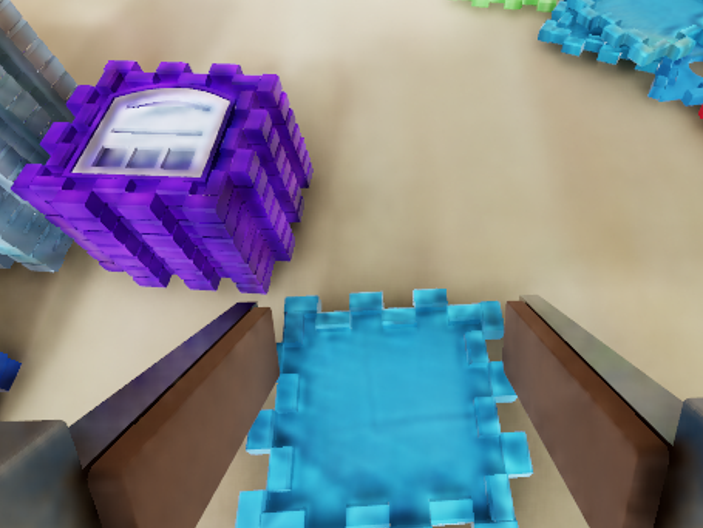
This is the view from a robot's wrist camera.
What depth would a depth sensor at the camera report for the spot at (308, 524)?
(a) 6.8 centimeters
(b) 11.2 centimeters
=> a
how far is the purple ridged block seen at (269, 243) from the spot at (641, 236) in real life
(a) 19.8 centimeters
(b) 11.1 centimeters
=> b
Checking: how far is the purple ridged block seen at (269, 243) from my camera right now?
(a) 112.3 centimeters
(b) 25.3 centimeters
(c) 53.3 centimeters
(d) 12.0 centimeters
=> d
I'd like the distance from the camera to the spot at (98, 295).
(a) 21.0 centimeters
(b) 12.7 centimeters
=> b
